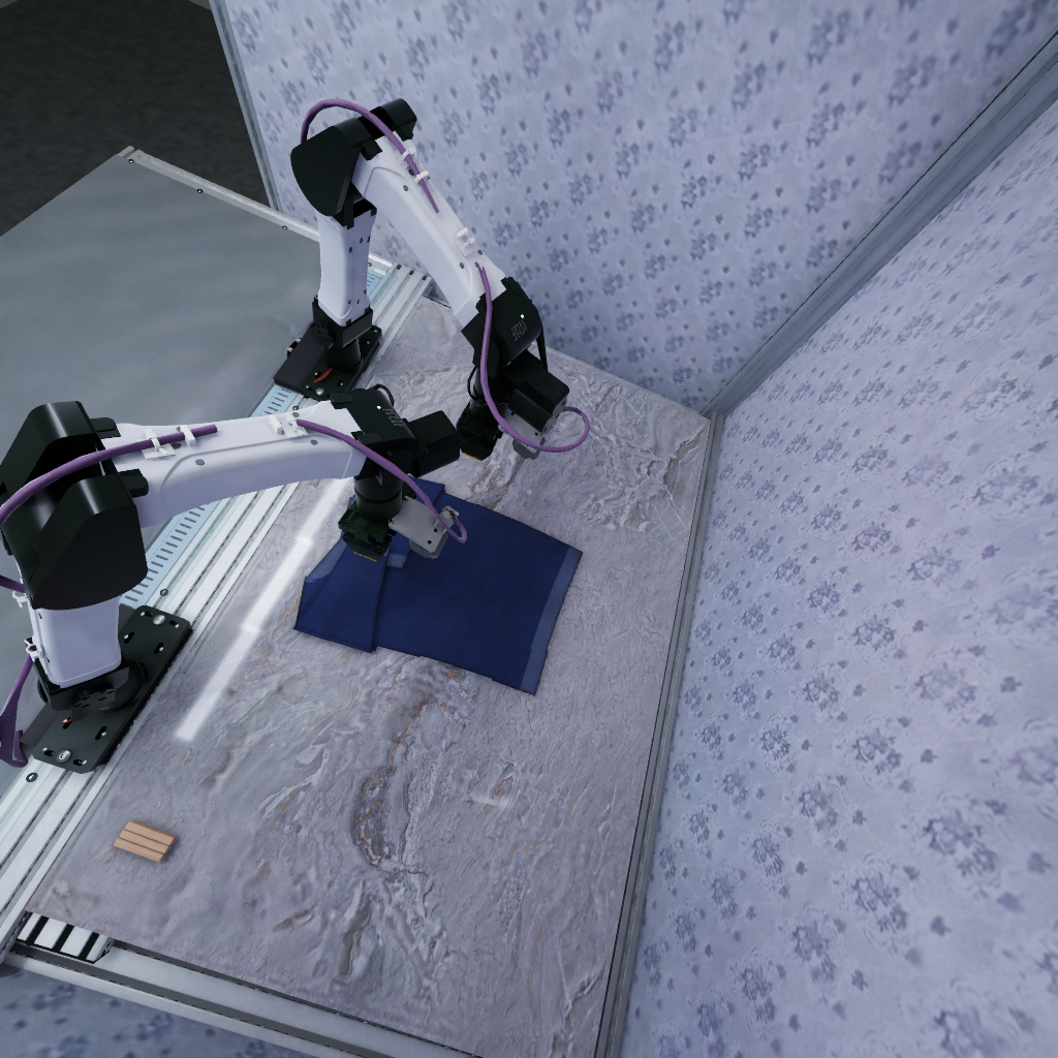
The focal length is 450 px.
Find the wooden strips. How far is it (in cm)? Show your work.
Pixel: (144, 838)
Edges: (121, 832), (169, 849)
Apparent size = sqrt((169 - 121)^2 + (849 - 832)^2) = 51 px
True size ≈ 5.9 cm
Depth = focal length * true size / apparent size = 450 * 5.9 / 51 = 52.1 cm
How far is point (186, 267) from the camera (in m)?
0.865
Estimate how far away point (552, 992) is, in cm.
58.2
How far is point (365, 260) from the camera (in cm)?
62.2
